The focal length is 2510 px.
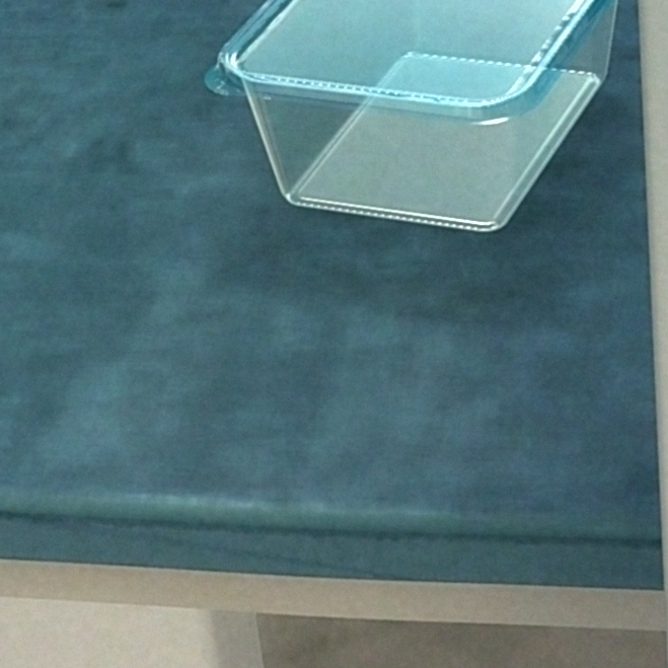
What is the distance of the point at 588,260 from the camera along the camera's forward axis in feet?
2.628

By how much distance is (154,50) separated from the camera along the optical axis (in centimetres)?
95.3

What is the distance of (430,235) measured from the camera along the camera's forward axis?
823 millimetres

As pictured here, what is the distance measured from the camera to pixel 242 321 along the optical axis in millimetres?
792

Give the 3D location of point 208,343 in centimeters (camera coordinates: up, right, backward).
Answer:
(-0.3, -3.9, -78.5)

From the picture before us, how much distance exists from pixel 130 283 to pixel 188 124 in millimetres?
104

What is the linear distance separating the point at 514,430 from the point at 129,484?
4.44 inches

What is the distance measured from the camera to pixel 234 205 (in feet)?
2.795

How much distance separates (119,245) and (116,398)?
8.8 centimetres

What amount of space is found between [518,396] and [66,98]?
0.262 meters

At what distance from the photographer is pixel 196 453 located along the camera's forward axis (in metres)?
0.737

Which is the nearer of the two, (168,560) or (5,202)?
(168,560)

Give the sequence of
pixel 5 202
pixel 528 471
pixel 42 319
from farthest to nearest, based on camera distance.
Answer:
pixel 5 202
pixel 42 319
pixel 528 471

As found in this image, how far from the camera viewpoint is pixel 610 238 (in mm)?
810

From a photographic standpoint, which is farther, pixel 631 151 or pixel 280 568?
pixel 631 151

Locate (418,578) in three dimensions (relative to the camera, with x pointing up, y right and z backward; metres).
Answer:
(-0.069, 0.024, -0.714)

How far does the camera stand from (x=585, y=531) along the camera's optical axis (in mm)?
694

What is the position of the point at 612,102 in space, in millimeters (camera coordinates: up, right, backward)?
(81, 98, -883)

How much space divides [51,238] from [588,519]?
0.787 ft

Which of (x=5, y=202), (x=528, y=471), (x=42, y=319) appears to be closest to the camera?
(x=528, y=471)

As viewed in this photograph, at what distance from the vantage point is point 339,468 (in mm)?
724

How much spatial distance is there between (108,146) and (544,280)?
0.185 m
